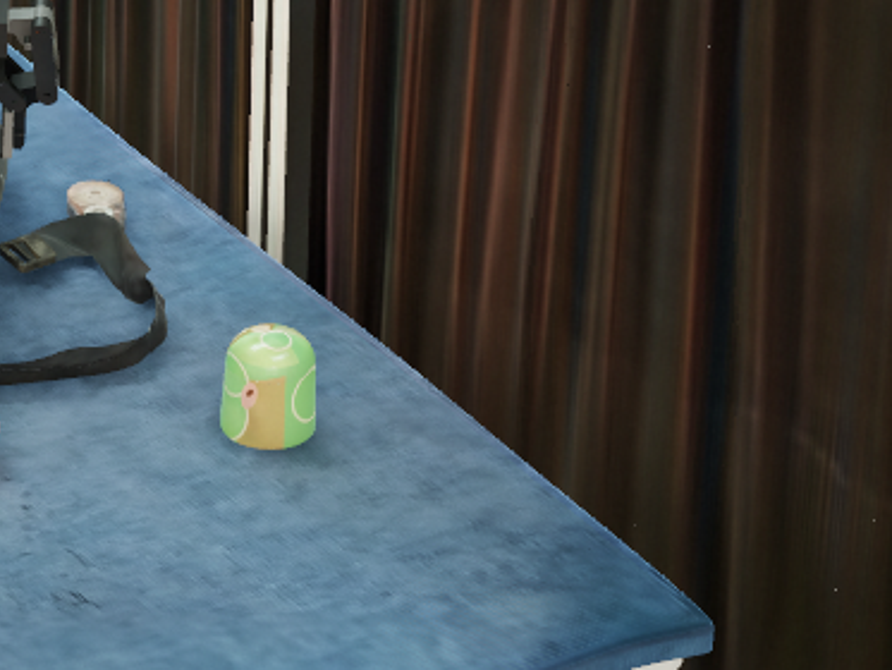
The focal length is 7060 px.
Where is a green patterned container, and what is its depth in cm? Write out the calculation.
Pixel: (247, 422)
Endpoints: (222, 403), (315, 411)
Size in the image = sqrt((315 - 222)^2 + (411 - 403)^2) = 93 px
Real size ≈ 5.4 cm
Depth = focal length * real size / size in the image = 7060 * 5.4 / 93 = 409.9 cm
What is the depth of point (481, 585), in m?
3.969
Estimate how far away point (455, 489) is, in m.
4.060
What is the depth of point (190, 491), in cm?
405.3
